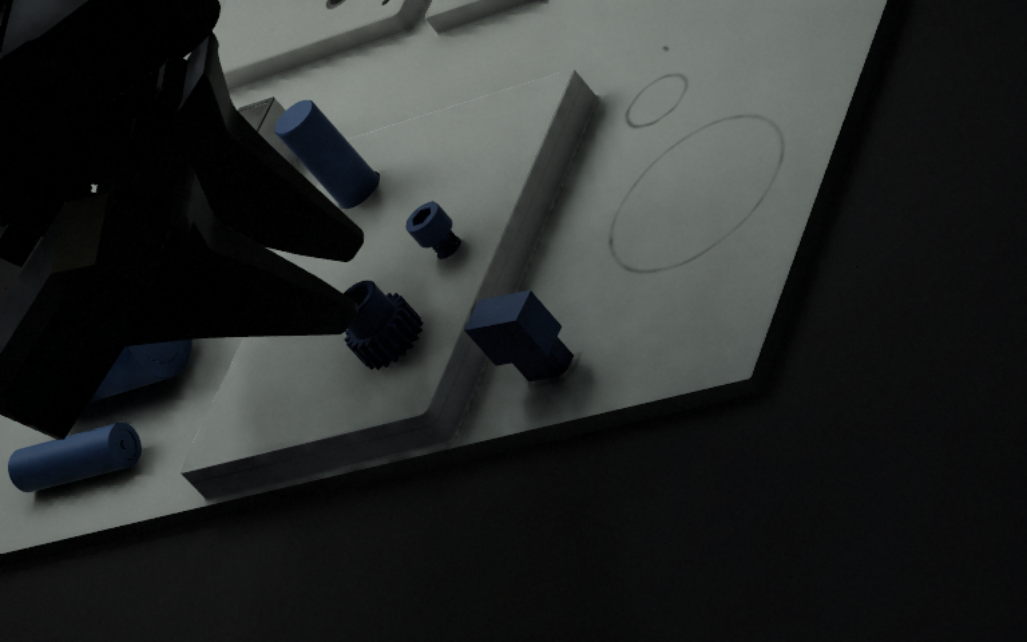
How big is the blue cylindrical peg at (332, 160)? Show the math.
Actual size ≈ 3.9 cm
Endpoints: (287, 109), (366, 199)
Size in pixels = √((366 − 287)² + (199 − 109)²) = 120 px
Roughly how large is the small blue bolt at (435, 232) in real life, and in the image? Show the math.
Actual size ≈ 1.8 cm
Endpoints: (415, 209), (453, 252)
Size in pixels = √((453 − 415)² + (252 − 209)²) = 57 px
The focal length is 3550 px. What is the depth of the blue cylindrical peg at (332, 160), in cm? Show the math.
Depth = focal length × actual size ÷ size in pixels = 3550 × 3.9 ÷ 120 = 115.4 cm
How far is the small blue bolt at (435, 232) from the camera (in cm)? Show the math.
Depth = focal length × actual size ÷ size in pixels = 3550 × 1.8 ÷ 57 = 112.1 cm
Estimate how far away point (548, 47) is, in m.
1.192
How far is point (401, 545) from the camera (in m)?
1.047
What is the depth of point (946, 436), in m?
0.925
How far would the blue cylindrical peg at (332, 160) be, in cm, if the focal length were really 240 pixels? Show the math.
Depth = focal length × actual size ÷ size in pixels = 240 × 3.9 ÷ 120 = 7.8 cm
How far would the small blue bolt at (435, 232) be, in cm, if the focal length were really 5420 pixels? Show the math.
Depth = focal length × actual size ÷ size in pixels = 5420 × 1.8 ÷ 57 = 171.2 cm
